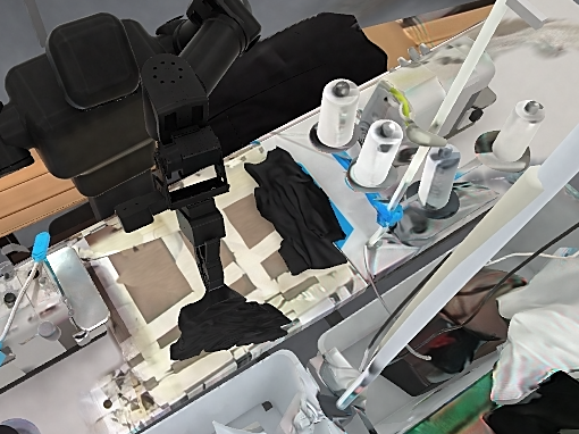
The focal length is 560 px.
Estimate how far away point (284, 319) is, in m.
1.190
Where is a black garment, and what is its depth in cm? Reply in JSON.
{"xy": [203, 327], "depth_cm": 102.0}
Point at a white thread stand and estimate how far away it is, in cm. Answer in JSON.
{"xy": [422, 139], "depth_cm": 100.8}
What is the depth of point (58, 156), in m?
1.198
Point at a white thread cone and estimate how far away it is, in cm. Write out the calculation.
Position in the image: (333, 133)
Edges: (332, 146), (343, 79)
Span in the image = √((343 - 332)² + (146 - 79)²) = 68 px
True span ≈ 16.1 cm
Distance = focal length · true span / span in the image = 560 · 16.1 / 68 = 132.6 cm
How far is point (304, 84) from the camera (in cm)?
188.2
